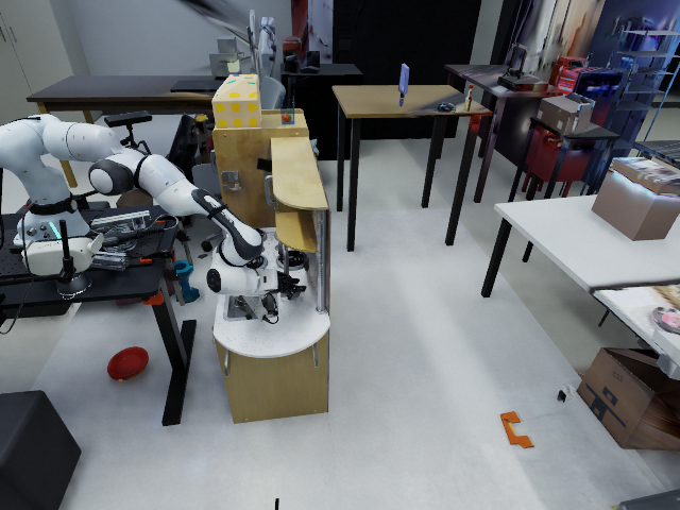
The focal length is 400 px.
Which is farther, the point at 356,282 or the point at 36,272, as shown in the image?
the point at 356,282

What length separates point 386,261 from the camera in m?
2.627

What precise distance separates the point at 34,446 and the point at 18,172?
0.852 m

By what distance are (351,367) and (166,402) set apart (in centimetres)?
82.3

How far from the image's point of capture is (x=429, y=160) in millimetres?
3036

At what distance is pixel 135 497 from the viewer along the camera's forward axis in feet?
4.631

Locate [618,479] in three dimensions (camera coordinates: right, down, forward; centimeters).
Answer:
(105.0, 84.6, 150.2)

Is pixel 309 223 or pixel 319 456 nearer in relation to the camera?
pixel 309 223

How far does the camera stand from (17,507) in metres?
1.237

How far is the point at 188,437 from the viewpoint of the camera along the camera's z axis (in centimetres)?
160.1

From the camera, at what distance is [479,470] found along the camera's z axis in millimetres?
1520

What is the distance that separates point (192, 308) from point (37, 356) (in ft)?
2.386

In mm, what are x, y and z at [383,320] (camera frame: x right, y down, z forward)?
(235, 356, 2176)

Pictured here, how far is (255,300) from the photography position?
128.9 centimetres

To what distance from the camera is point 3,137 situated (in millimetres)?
1110

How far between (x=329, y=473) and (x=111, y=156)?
51.57 inches

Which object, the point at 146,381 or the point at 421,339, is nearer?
the point at 146,381
